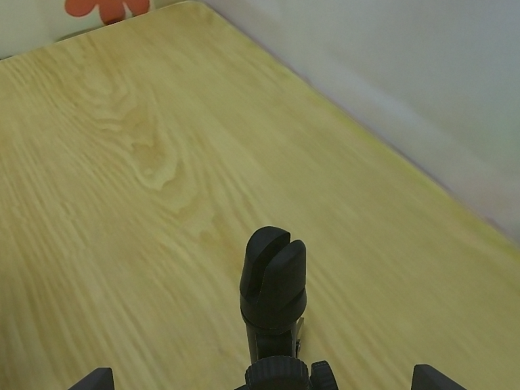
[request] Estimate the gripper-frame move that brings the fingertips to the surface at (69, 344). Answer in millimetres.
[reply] Left by 130 millimetres, then down by 155 millimetres, then forward by 217 millimetres.
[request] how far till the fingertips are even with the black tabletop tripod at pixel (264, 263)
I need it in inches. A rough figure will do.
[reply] 3 inches.
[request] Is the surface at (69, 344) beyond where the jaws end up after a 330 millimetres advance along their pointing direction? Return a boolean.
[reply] False
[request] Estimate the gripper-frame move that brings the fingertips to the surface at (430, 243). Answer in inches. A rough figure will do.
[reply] Right by 5 inches, then down by 4 inches, then forward by 11 inches.
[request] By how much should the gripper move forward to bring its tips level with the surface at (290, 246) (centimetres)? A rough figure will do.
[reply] 6 centimetres.
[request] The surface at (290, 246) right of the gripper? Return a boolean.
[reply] True
